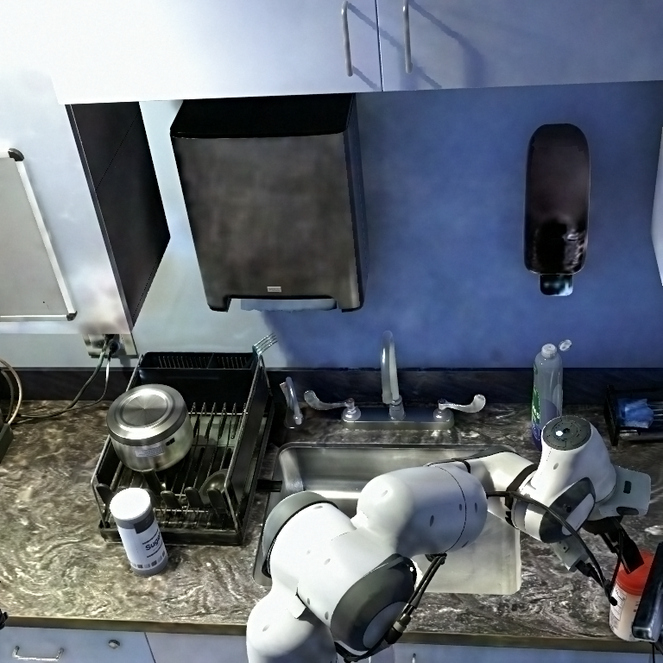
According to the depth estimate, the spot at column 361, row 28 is 4.7 feet from the camera.
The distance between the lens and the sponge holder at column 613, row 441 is 7.0 feet.
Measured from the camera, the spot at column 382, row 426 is 7.4 feet away.
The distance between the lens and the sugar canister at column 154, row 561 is 6.6 feet.
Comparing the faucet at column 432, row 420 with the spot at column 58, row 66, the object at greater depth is the faucet at column 432, row 420.
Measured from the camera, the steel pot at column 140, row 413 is 6.7 feet away.
